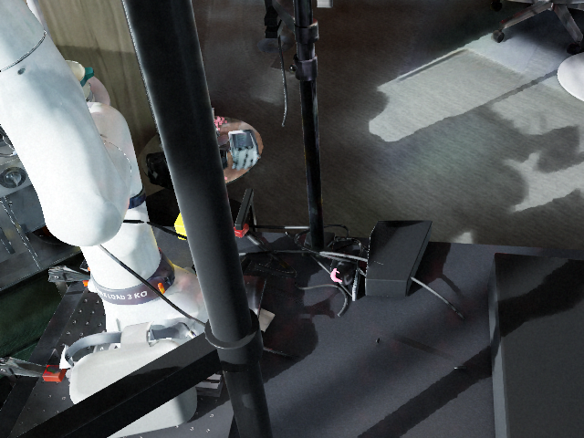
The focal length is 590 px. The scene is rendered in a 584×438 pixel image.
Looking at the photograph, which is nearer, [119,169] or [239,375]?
[239,375]

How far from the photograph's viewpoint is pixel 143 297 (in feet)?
3.08

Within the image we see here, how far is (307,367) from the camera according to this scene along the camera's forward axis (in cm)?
101.1

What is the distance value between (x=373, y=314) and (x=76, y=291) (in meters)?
0.59

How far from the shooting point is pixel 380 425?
0.92 metres

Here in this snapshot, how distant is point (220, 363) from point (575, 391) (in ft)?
1.86

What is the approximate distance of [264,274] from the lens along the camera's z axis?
3.856 feet

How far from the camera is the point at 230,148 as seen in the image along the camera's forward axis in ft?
6.96

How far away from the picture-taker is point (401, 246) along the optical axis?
1.14 metres

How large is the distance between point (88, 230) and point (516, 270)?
27.80 inches

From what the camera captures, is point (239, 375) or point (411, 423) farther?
point (411, 423)

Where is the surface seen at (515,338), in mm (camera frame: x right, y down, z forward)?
(347, 187, 919)

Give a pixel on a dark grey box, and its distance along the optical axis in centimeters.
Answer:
(393,278), 108.3 centimeters

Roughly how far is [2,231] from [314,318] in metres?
0.80

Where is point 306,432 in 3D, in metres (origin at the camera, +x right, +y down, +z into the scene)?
(0.022, 0.334, 0.923)

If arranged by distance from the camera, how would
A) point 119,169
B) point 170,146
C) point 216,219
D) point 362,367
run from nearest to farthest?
point 170,146
point 216,219
point 119,169
point 362,367

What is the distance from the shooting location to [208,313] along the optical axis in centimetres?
52.2

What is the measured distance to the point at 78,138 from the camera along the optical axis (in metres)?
0.73
